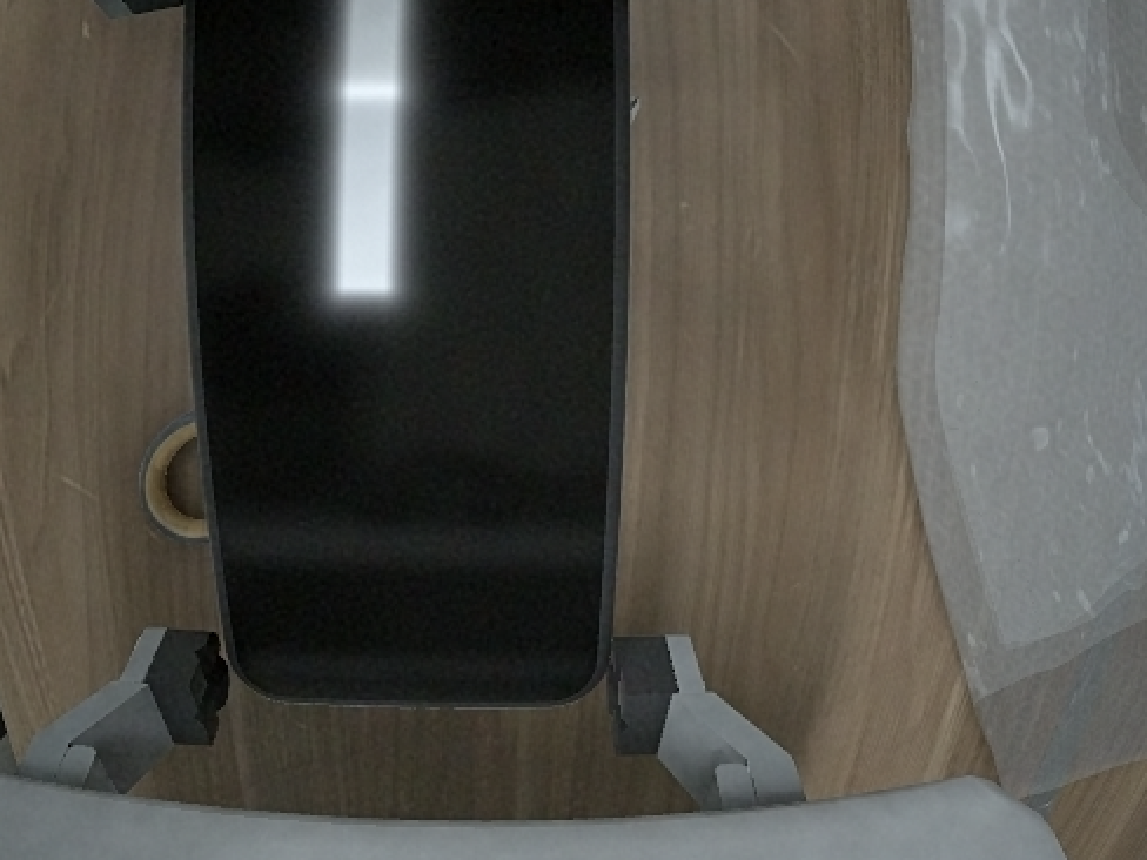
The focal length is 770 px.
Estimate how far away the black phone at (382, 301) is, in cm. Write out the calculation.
Actual size ≈ 7.5 cm
Edge pixels: (185, 301), (629, 301)
Size in pixels = 629 − 185 = 444 px
Depth = focal length × actual size ÷ size in pixels = 770 × 7.5 ÷ 444 = 13.0 cm
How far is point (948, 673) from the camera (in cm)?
25.5
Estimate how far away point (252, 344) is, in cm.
12.4
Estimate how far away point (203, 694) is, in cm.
13.3
